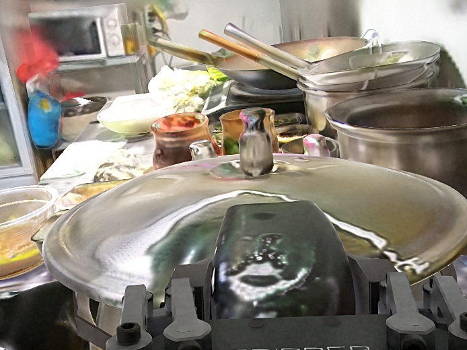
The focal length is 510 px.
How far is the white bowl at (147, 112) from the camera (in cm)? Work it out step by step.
Actual span ≈ 19.6 cm
Opposite edges: (101, 123), (177, 108)
Apparent span = sqrt((177 - 101)^2 + (123 - 108)^2) = 77 px
Depth = focal length * actual span / apparent span = 510 * 19.6 / 77 = 129.8 cm
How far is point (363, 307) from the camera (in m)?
0.182
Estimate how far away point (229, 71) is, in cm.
122.0
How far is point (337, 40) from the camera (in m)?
1.426
